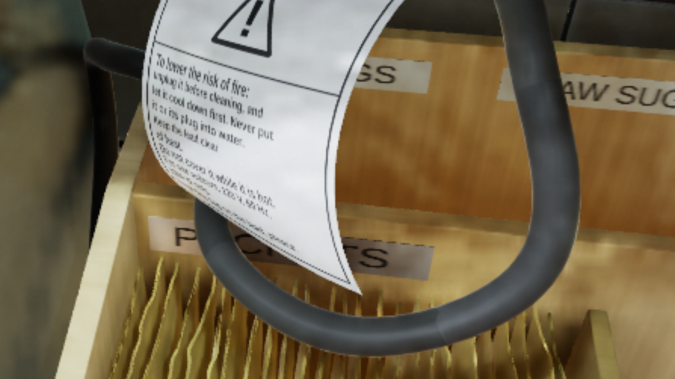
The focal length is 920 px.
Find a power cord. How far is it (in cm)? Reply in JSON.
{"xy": [234, 26], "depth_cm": 18.5}
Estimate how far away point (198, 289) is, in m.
0.25
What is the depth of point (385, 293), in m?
0.24
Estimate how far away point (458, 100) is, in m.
0.30
